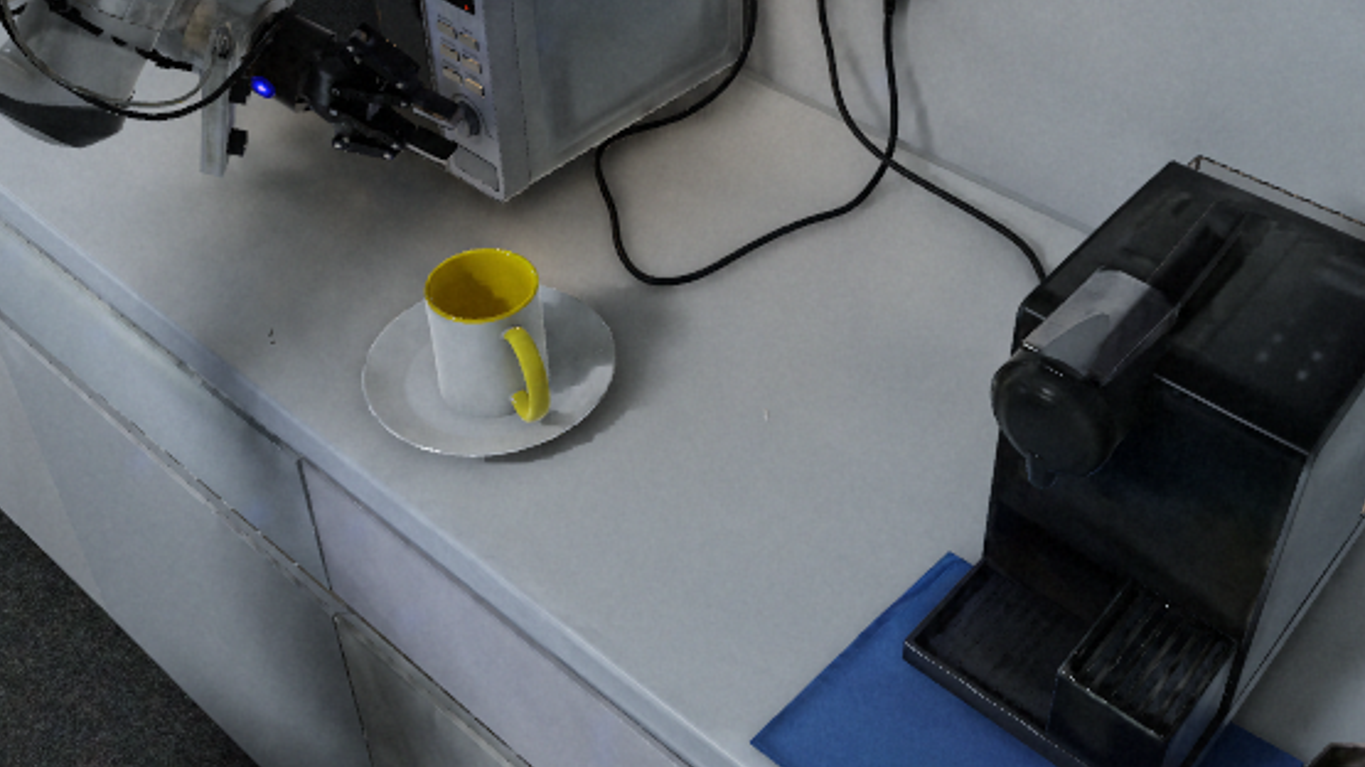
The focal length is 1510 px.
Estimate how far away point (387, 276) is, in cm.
123.7
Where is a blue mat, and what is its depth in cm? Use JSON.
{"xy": [859, 743], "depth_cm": 88.4}
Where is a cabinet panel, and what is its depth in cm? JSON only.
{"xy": [185, 583], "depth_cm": 155.8}
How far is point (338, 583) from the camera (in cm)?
123.5
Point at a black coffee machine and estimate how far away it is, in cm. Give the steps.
Pixel: (1107, 534)
Opposite edges: (1050, 761), (1286, 191)
Apparent size = sqrt((1286 - 1050)^2 + (761 - 191)^2) = 617 px
Physical size ≈ 36.3 cm
Depth = focal length * physical size / apparent size = 1510 * 36.3 / 617 = 88.8 cm
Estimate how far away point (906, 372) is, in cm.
114.1
